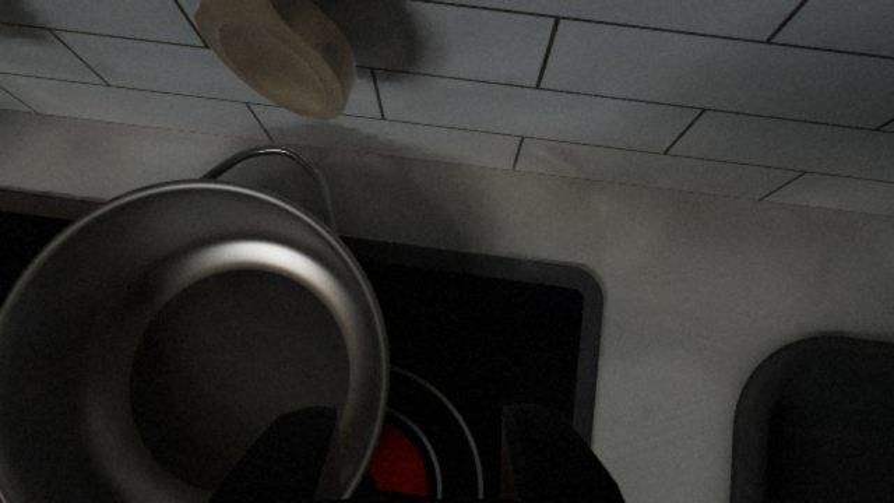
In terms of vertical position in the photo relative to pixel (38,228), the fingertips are further down.
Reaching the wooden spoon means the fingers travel 31 millimetres to the left, 77 millimetres up and 38 millimetres forward.
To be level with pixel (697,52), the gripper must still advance 49 millimetres.
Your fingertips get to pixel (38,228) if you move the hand 154 millimetres to the left, 12 millimetres up and 125 millimetres forward.
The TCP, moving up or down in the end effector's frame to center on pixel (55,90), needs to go 64 millimetres up.
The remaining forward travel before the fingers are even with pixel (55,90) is 128 millimetres.
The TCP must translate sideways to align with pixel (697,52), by 67 millimetres to the right.
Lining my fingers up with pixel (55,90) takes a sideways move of 140 millimetres to the left.
